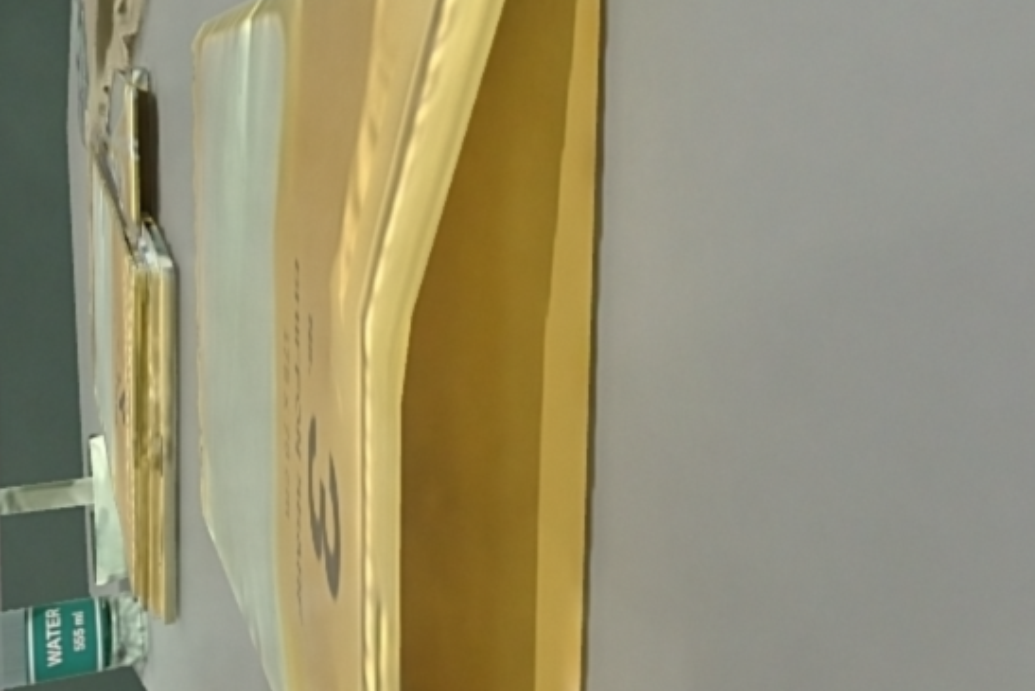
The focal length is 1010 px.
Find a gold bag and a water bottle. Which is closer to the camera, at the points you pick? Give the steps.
Gold bag: at (337, 125), depth ≈ 21.1 cm
Water bottle: at (108, 638), depth ≈ 86.8 cm
Compare the depths: 21.1 < 86.8
Closer: gold bag
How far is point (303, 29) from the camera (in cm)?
25.7
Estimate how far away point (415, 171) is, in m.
0.151
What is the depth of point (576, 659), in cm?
15.3
